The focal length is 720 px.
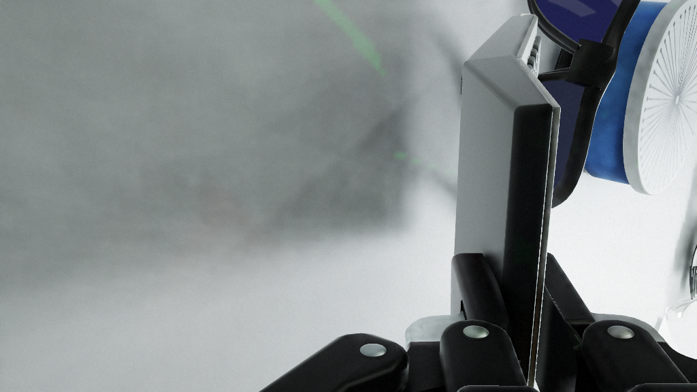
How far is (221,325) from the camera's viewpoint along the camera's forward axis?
209mm

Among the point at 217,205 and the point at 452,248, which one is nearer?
the point at 217,205

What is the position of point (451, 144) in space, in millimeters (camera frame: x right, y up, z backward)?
(40, 20, -282)

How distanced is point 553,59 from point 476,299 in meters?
0.220

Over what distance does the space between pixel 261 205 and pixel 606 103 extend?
0.701ft

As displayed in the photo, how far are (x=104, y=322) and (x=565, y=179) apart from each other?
7.09 inches

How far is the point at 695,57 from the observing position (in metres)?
0.383

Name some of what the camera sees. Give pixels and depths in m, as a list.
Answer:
- silver calculator (498, 169): 0.146 m

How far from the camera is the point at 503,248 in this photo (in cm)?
14.4

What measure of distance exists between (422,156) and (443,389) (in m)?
0.159

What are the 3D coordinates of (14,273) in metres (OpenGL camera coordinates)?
(-0.073, -0.017, -0.158)

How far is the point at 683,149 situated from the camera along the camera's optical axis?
0.405m

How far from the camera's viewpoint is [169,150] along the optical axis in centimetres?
18.2

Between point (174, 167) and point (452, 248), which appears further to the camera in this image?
point (452, 248)

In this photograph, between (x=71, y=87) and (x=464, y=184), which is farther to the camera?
(x=464, y=184)

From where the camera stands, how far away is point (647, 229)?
50.2 cm

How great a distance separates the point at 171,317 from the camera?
0.194 meters

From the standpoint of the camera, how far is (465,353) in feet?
0.379
